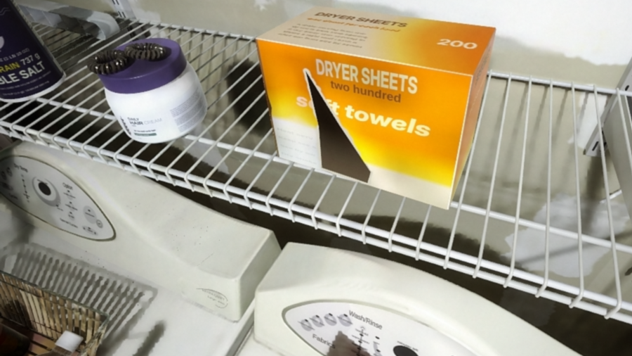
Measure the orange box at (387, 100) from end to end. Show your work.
Actual size ≈ 18.5 cm
Endpoints: (262, 74), (477, 120)
Apparent size = √((477 − 262)² + (120 − 74)²) = 220 px
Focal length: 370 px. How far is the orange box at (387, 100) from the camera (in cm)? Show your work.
Depth = focal length × actual size / apparent size = 370 × 18.5 / 220 = 31.1 cm
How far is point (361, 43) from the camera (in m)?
0.291
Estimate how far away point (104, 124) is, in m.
1.084
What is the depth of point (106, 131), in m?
1.112
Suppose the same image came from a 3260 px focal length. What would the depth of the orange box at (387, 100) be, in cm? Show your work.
Depth = focal length × actual size / apparent size = 3260 × 18.5 / 220 = 274.1 cm
